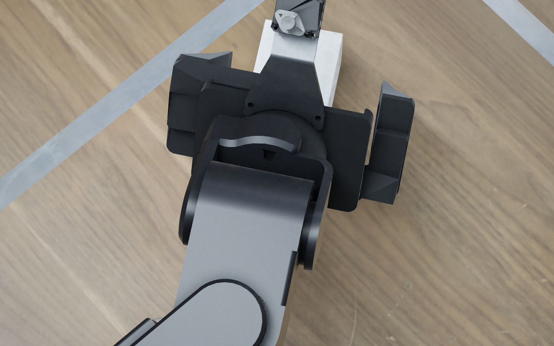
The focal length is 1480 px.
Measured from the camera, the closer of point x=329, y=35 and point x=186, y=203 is point x=186, y=203.
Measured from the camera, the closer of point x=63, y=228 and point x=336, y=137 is point x=336, y=137.
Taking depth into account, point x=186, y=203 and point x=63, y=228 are 0.232 m apart.
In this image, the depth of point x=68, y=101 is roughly 1.027 m.
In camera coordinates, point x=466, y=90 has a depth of 1.025 m.
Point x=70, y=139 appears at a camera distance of 1.019 m.
